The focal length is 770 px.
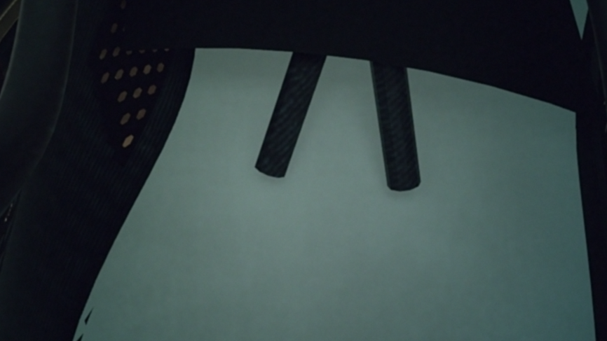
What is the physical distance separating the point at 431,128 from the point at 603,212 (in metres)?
0.03

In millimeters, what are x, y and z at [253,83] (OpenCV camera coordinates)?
(-9, -15, 130)

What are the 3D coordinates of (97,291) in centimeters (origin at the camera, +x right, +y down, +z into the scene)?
(-2.9, 1.7, 10.7)

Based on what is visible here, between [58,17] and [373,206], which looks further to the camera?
[373,206]

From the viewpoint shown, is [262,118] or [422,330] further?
[262,118]

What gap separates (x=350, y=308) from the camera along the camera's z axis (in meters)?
0.11

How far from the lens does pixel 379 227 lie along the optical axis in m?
0.11

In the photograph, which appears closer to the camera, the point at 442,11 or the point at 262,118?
the point at 442,11

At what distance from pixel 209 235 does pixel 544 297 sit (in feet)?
0.16

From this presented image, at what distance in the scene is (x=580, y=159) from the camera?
12.4 centimetres

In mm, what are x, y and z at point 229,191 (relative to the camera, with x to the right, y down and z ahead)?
(-11, 3, 116)

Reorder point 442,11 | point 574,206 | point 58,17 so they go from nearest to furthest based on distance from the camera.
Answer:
point 58,17 < point 442,11 < point 574,206

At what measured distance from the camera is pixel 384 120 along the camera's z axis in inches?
4.24

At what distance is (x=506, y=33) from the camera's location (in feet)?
0.32

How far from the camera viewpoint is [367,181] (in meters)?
0.12

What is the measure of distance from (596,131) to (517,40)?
34 millimetres

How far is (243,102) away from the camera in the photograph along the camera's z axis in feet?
0.42

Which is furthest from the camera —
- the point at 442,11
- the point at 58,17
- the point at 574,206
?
the point at 574,206

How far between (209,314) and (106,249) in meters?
0.02

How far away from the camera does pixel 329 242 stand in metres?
0.11

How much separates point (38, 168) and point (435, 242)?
0.06 m

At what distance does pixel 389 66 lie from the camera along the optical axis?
0.10m

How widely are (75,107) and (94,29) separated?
11 mm
